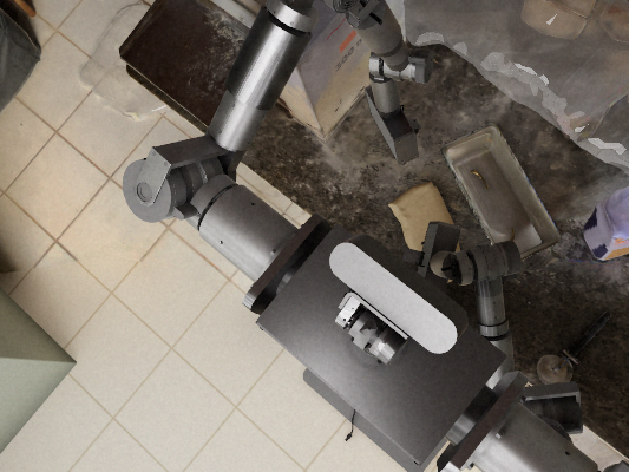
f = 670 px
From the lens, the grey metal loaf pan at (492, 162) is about 4.9 feet away.
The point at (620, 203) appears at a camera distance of 4.3 feet.
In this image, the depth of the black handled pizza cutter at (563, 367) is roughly 4.6 feet.
